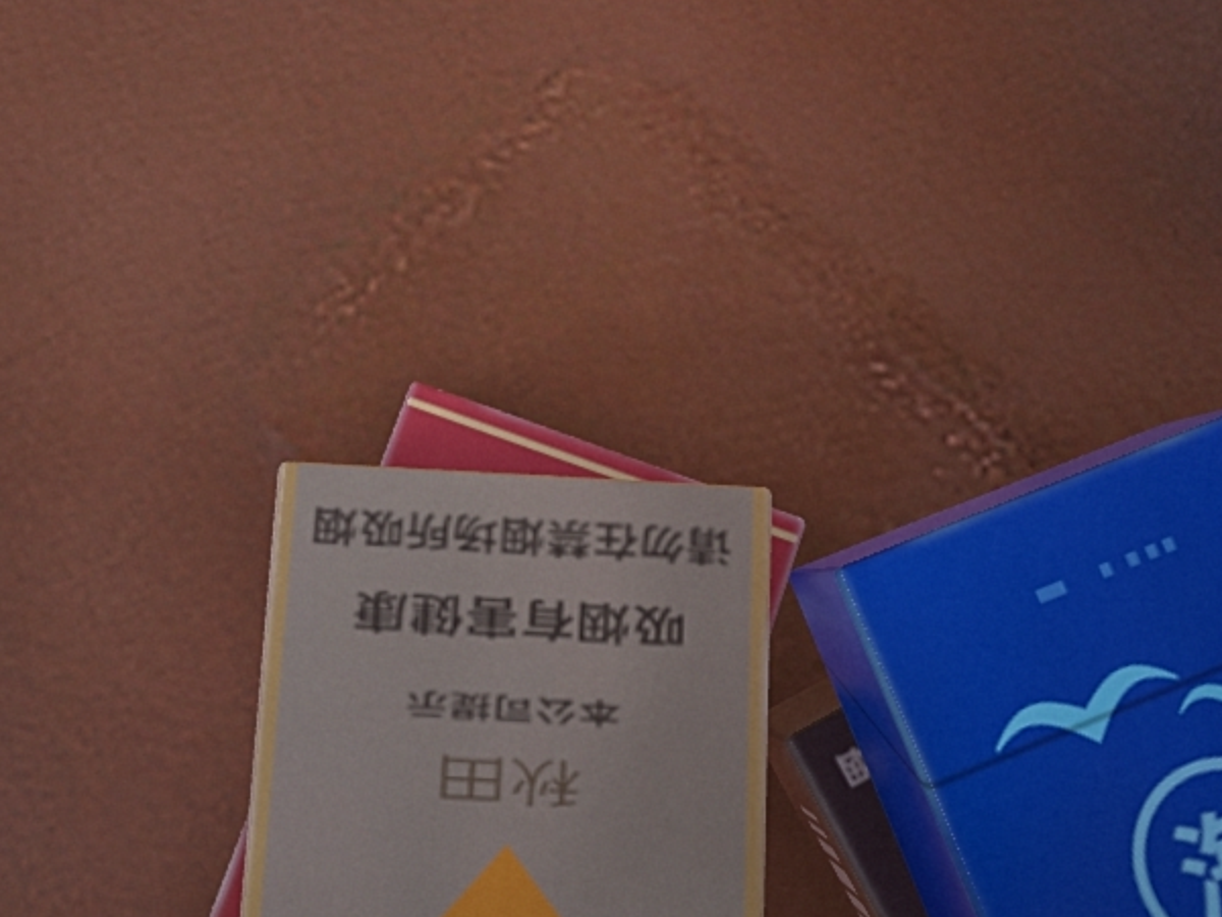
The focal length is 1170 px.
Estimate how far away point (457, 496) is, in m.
0.13
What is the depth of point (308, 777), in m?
0.12
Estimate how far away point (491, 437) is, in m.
0.15
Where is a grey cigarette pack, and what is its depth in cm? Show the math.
Position in the image: (436, 820)
Edges: (248, 823), (765, 833)
Size in the image = √((765 - 248)² + (833 - 823)²) = 517 px
True size ≈ 5.5 cm
Depth = focal length · true size / size in the image = 1170 · 5.5 / 517 = 12.4 cm
